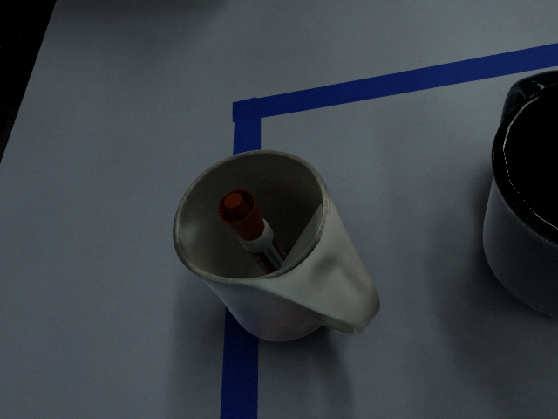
> Range to the spot at 462,133 (mm)? Answer in JSON.
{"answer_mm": 367}
> How far does the spot at 462,133 sit from the spot at 244,185 (mm)? Answer in JSON.
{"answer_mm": 179}
> The spot at 244,185 — depth (mm)? Answer in JSON.
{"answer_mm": 290}
> Which of the spot at 202,278 and the spot at 30,393 is at the greater distance from the camera? Answer in JSON.
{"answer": "spot at 30,393"}
> Which has more distance from the camera: the spot at 150,309 or the spot at 472,325? Answer in JSON.
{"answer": "spot at 150,309"}
> Estimate how far from the lens the spot at 281,310 is. I need it in mm. Answer in JSON.
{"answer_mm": 265}
> Find the real distance, not the image one, between the spot at 150,309 and the spot at 281,310. I need it in mm. Answer in JSON.
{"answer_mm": 131}
